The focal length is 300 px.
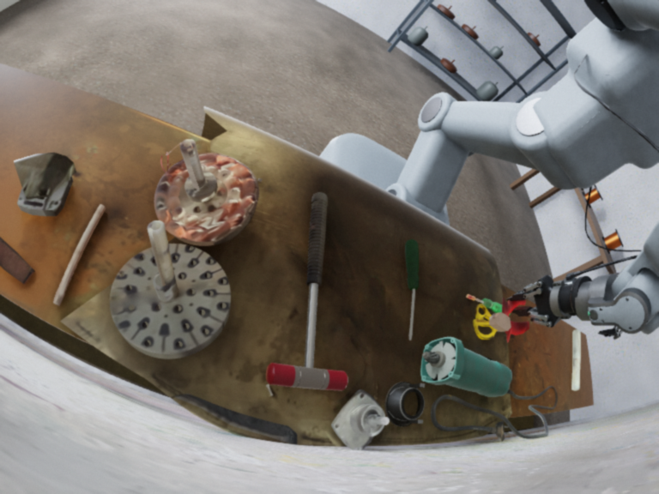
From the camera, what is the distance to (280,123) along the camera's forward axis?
1294 mm

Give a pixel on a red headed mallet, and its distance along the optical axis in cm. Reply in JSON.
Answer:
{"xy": [310, 376], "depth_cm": 32.1}

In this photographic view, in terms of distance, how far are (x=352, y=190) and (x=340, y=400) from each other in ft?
1.16

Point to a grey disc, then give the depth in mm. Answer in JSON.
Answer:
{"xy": [155, 317], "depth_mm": 255}

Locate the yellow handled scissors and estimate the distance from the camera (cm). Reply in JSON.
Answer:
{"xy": [480, 322], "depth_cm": 54.9}

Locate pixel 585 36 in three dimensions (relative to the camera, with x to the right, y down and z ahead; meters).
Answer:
(0.475, -0.391, 0.304)

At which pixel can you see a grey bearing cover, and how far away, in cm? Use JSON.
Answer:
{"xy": [359, 415], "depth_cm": 31.7}

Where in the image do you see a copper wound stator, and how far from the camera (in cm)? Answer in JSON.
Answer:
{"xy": [207, 206], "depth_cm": 34.2}

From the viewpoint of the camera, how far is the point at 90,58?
2.957 feet

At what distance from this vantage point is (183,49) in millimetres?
1215

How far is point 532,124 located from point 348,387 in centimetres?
58.3

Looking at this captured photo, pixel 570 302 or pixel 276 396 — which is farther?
pixel 570 302

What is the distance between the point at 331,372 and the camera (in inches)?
13.36

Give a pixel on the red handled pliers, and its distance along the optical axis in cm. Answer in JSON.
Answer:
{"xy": [508, 327], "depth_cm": 47.0}

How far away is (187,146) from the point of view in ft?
0.89

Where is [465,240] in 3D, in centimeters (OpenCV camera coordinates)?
(33.2, -1.6, 67.7)

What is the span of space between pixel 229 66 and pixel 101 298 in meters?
1.49

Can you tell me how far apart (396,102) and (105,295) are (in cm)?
224.4

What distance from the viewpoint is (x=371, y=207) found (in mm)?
541

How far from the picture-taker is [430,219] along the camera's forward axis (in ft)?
2.08

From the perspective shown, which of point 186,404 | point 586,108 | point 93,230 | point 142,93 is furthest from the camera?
point 142,93

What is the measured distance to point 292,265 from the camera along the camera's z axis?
407 mm

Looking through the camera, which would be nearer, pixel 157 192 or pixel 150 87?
pixel 157 192
